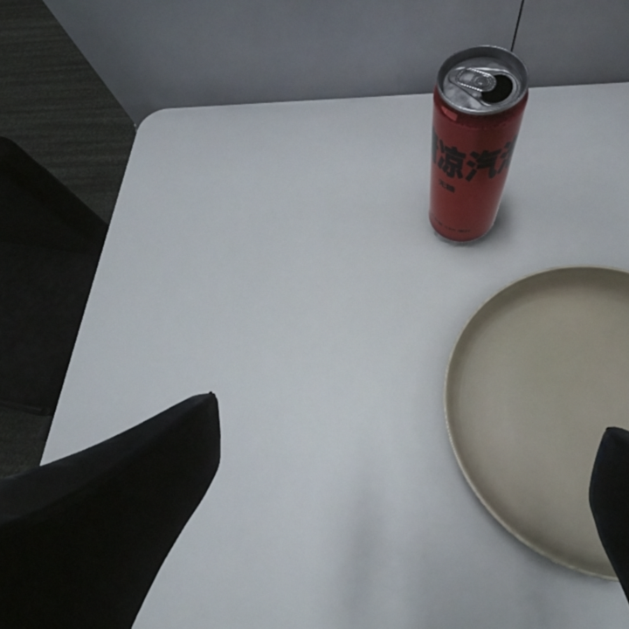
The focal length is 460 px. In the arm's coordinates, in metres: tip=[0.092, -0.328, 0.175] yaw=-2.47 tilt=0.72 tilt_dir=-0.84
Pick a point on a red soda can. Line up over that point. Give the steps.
Red soda can: pixel (479, 106)
Spot straight below the gripper: (410, 478)
Gap right in the image ~ 0.031 m
Gap up in the image ~ 0.204 m
Image right, in the arm's axes = (cos(yaw), sin(yaw)) = (cos(-2.47), sin(-2.47)) = (-0.783, -0.622)
Image up, in the arm's axes = (-sin(yaw), cos(yaw)) = (0.622, -0.783)
Move = gap right * image right + gap up * image up = 0.031 * (-0.783, -0.622) + 0.204 * (0.622, -0.783) = (0.103, -0.179) m
Target = tip + move = (0.092, -0.328) + (0.103, -0.179) = (0.195, -0.507) m
Distance to move = sqrt(0.103**2 + (-0.179)**2) = 0.207 m
Lined up before the move (within 0.02 m)? 0.207 >= 0.02, so no
